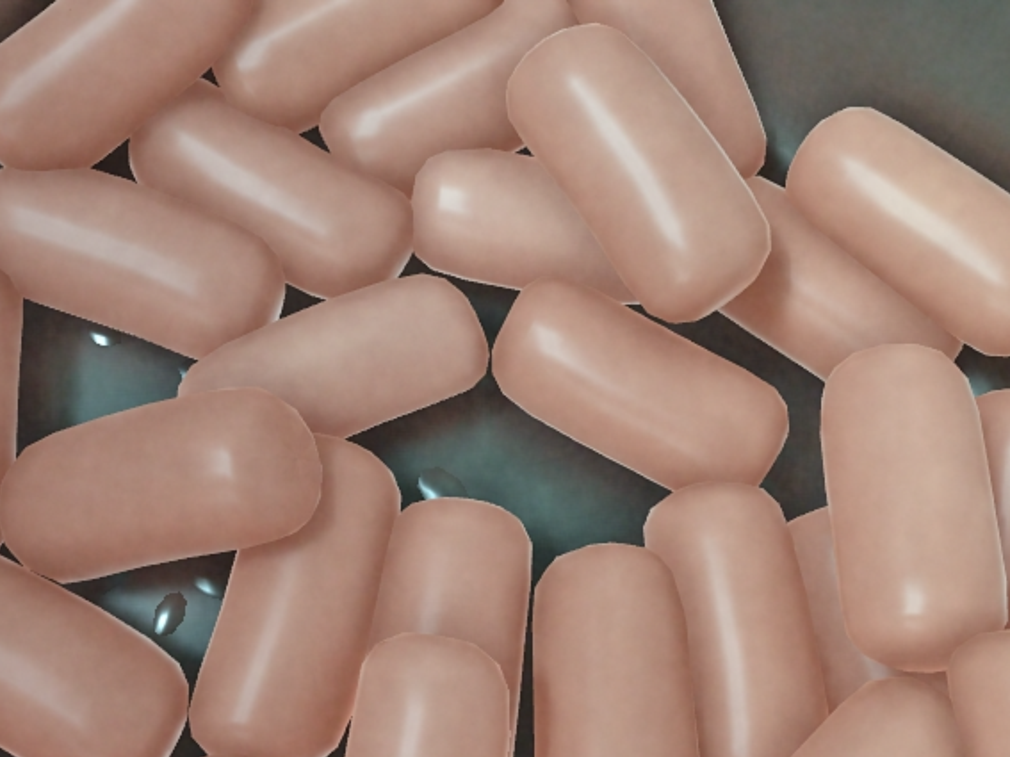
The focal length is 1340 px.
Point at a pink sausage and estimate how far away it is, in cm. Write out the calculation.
Location: (925, 232)
Edge pixels: (889, 285), (973, 169)
Apparent size = sqrt((973 - 889)^2 + (285 - 169)^2) = 143 px
Real size ≈ 1.8 cm
Depth = focal length * real size / apparent size = 1340 * 1.8 / 143 = 16.9 cm
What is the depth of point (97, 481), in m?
0.15
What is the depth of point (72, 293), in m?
0.17
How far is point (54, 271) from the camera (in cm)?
16.7
